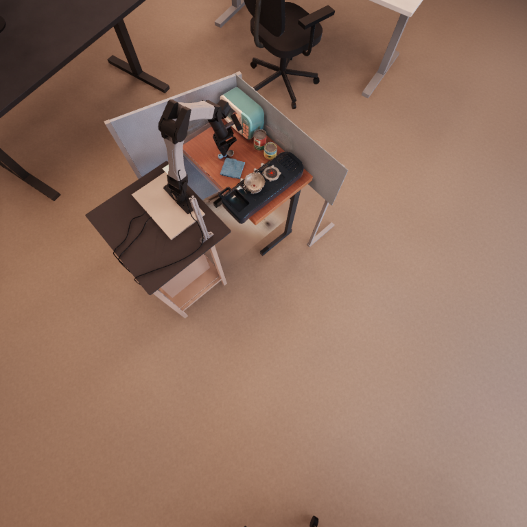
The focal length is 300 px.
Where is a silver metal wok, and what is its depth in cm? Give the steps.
Position in the image: (259, 181)
Opposite edges: (244, 185), (264, 178)
Span in pixels = sqrt((264 - 244)^2 + (185 - 178)^2) = 21 px
Physical span: about 9.8 cm
Depth = focal length * physical span / span in pixels = 300 * 9.8 / 21 = 140.0 cm
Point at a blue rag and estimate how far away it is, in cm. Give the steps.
Position in the image: (230, 171)
Opposite edges: (223, 165), (242, 171)
Span in pixels = sqrt((242 - 223)^2 + (171 - 165)^2) = 20 px
Physical span: about 10.3 cm
Depth = focal length * physical span / span in pixels = 300 * 10.3 / 20 = 154.5 cm
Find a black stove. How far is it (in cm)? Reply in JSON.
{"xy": [239, 205], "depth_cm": 147.5}
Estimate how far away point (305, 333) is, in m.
2.00
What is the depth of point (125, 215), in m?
1.47
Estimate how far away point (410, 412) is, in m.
1.85
